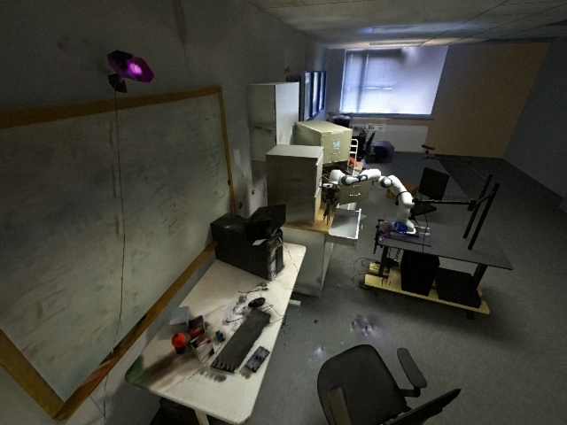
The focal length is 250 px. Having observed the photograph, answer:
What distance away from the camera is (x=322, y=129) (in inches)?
108.04

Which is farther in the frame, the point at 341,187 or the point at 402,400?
the point at 341,187

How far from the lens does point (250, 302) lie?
6.115ft

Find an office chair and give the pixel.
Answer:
(355, 370)

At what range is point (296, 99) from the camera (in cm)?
321.5

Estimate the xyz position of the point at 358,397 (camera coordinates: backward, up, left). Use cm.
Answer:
(-155.4, -114.1, -46.0)

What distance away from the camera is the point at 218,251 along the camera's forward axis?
2.276 metres

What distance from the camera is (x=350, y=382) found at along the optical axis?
1.635m

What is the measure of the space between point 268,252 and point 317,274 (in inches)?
37.76

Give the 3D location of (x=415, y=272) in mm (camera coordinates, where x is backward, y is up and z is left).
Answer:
(-2607, -617, -1357)

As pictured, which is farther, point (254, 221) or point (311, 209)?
point (311, 209)

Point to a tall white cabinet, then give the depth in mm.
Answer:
(292, 94), 3027 mm

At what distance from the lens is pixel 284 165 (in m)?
2.265

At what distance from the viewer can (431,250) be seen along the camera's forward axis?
7.850 ft

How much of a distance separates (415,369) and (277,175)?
174.4 cm

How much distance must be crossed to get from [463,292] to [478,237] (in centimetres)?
58.7

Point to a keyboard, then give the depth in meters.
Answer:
(221,362), 1.490 meters

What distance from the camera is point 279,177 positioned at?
2337 mm

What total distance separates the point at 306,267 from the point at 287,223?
1.807ft

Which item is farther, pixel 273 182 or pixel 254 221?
pixel 273 182

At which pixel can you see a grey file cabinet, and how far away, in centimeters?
(295, 181), 231.1 centimeters
